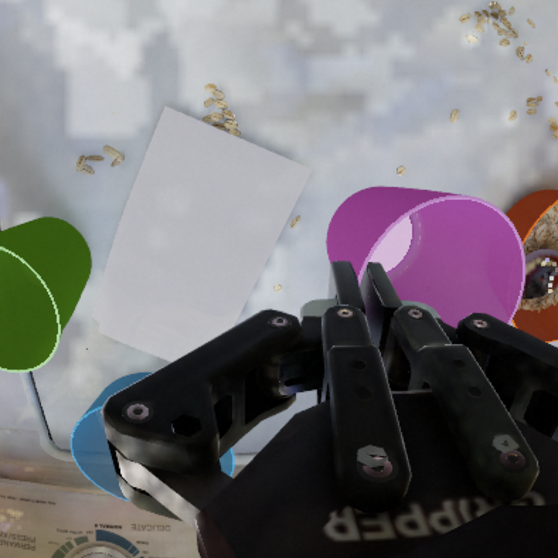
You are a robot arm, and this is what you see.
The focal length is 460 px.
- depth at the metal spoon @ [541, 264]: 31.5cm
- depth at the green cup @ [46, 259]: 21.7cm
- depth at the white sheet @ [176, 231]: 28.5cm
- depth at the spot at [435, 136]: 27.9cm
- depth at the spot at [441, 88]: 26.6cm
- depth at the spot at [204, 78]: 24.9cm
